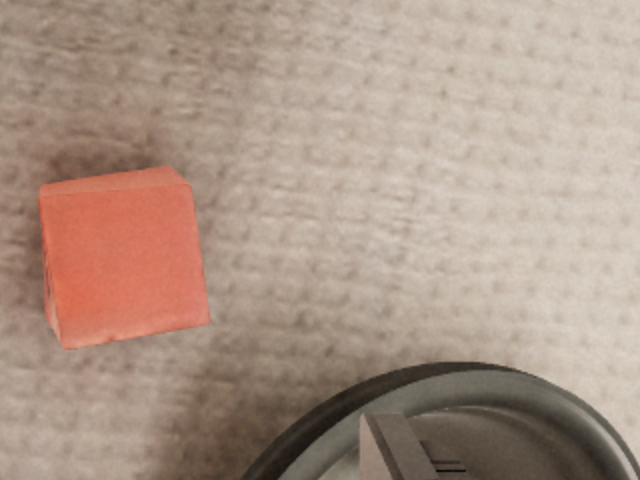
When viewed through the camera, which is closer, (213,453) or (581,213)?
(213,453)

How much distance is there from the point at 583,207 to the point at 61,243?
0.16 meters

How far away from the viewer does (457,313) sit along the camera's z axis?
0.33 m

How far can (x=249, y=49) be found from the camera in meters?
0.30

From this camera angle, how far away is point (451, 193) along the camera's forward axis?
32.7cm

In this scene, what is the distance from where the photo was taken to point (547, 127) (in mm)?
335

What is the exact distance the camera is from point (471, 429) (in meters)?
0.31

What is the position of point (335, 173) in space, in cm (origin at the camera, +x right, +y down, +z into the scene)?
(0.4, -1.9, 31.4)

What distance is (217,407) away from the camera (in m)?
0.31

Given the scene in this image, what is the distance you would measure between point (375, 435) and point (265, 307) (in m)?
0.14

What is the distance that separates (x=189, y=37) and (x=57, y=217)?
0.224 feet

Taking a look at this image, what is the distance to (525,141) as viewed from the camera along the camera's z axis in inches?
13.13

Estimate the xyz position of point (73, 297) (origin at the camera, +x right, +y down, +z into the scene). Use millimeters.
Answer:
(-57, 13, 257)

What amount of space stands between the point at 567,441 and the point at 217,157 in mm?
117

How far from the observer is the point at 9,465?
11.55 inches
